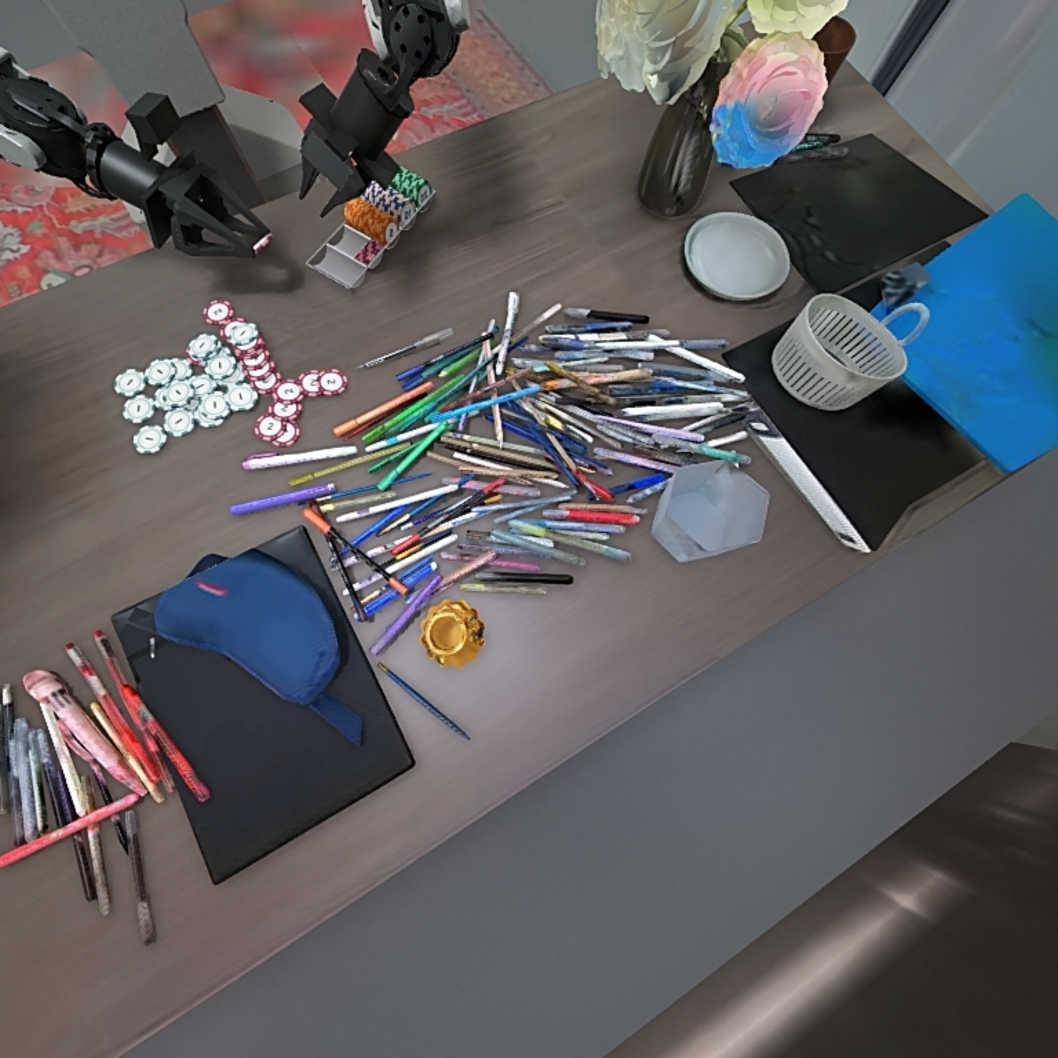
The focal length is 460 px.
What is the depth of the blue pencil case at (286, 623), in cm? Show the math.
True span ≈ 11.5 cm
Endpoints: (256, 678), (308, 585)
Apparent span = √((308 - 256)² + (678 - 585)²) = 107 px
Depth = focal length × true span / apparent span = 460 × 11.5 / 107 = 49.4 cm
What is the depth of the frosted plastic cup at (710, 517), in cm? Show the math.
True span ≈ 10.4 cm
Endpoints: (699, 464), (719, 553)
Apparent span = √((719 - 699)² + (553 - 464)²) = 91 px
Depth = focal length × true span / apparent span = 460 × 10.4 / 91 = 52.6 cm
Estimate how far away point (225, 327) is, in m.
0.63
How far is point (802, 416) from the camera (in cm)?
63.5
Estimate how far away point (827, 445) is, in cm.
62.6
